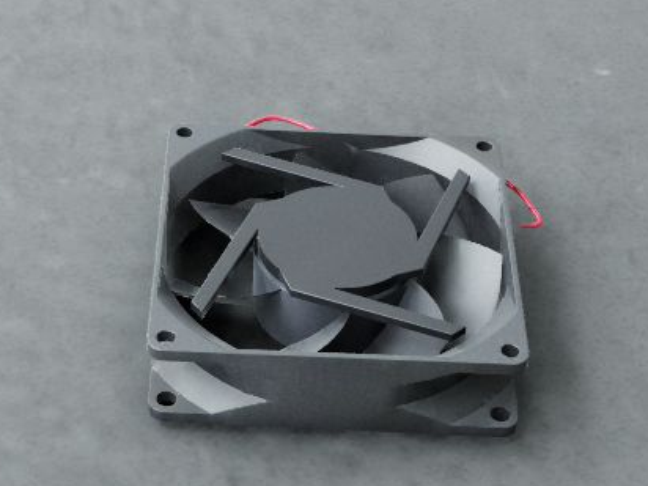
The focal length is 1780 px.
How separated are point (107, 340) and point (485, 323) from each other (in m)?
0.10

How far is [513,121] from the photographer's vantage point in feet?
1.80

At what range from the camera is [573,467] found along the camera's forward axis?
43.4 centimetres

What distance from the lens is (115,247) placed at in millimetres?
491

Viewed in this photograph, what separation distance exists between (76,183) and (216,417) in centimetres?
10.7

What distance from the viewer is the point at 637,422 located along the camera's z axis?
447 mm

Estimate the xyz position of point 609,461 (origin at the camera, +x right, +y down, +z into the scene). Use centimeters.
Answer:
(7.0, 5.4, 43.6)

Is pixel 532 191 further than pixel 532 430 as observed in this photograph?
Yes

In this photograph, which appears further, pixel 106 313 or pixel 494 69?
pixel 494 69

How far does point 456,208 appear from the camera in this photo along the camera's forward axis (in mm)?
489

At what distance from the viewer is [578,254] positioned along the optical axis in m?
0.50

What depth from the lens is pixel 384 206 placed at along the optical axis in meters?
0.47

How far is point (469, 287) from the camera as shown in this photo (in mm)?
463

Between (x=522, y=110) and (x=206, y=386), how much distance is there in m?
0.17

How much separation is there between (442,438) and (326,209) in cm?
6.8

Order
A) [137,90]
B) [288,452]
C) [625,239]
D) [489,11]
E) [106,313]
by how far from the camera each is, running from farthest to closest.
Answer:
[489,11] > [137,90] > [625,239] > [106,313] > [288,452]

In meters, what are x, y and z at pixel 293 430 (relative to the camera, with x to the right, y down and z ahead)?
(-0.008, 0.046, 0.440)
